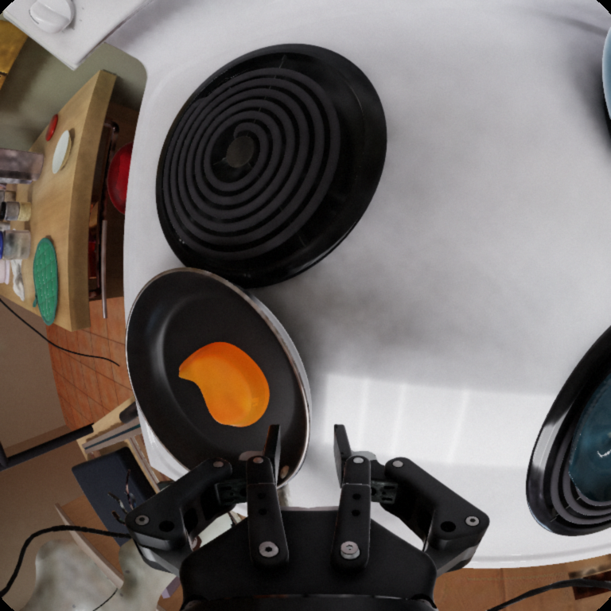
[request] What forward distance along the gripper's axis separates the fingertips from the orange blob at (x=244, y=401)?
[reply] about 2.3 inches
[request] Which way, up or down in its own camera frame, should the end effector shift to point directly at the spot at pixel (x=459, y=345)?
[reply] up
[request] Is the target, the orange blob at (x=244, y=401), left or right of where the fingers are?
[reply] left
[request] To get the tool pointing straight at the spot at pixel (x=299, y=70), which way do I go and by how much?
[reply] 0.3 inches left and 11.6 inches up
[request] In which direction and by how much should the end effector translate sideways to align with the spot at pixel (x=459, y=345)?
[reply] 4.2 inches right
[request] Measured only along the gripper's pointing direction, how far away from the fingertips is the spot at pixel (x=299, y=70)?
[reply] about 2.8 inches
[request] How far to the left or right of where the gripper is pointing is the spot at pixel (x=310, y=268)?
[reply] 0.1 inches right
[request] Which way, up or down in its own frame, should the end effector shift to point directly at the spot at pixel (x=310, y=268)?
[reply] up
